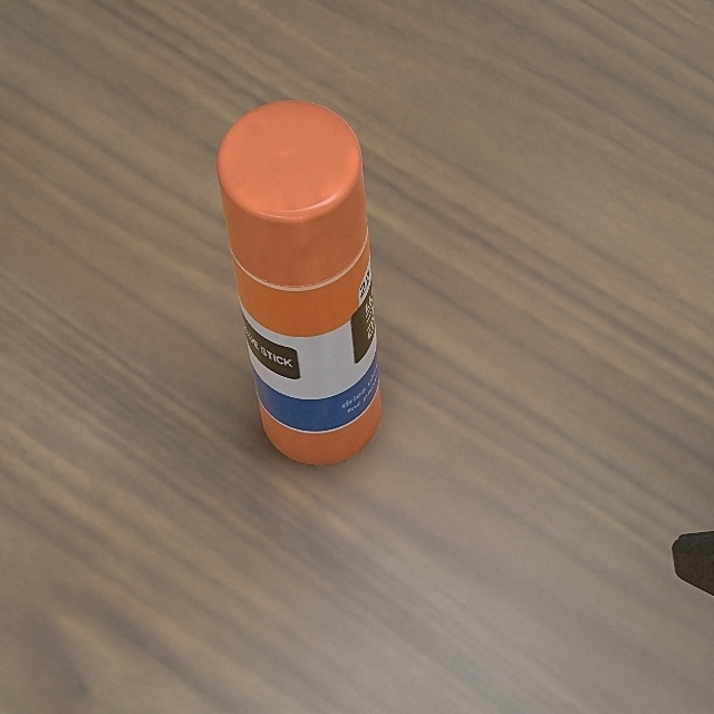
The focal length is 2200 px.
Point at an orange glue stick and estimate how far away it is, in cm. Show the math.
Pixel: (330, 407)
Edges: (250, 359), (375, 339)
Span in the image = √((375 − 250)² + (359 − 339)²) = 127 px
Real span ≈ 2.7 cm
Depth = focal length × real span / span in the image = 2200 × 2.7 / 127 = 46.8 cm
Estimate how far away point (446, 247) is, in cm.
51.9
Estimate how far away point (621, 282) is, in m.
0.512
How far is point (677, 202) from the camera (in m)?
0.522
